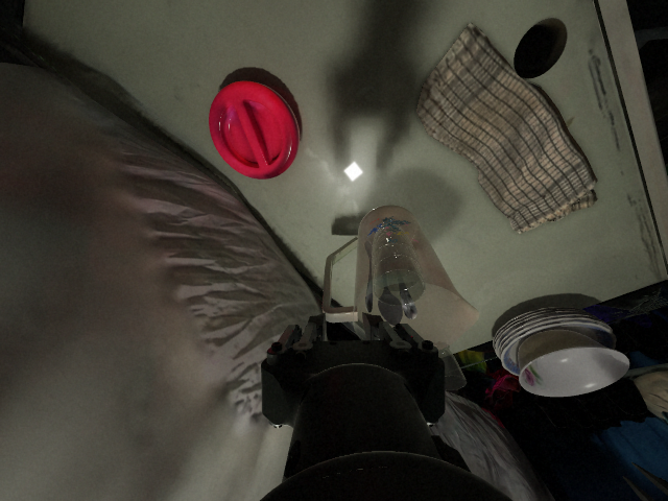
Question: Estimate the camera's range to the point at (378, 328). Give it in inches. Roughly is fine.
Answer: 6 in

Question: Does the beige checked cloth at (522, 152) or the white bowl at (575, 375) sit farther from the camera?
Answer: the white bowl

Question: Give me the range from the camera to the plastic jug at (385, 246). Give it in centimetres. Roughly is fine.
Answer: 30 cm

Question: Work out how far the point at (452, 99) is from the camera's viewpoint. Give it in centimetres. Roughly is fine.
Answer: 33 cm

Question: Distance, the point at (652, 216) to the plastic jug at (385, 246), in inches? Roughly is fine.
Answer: 20 in

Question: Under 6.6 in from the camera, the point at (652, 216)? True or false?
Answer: false

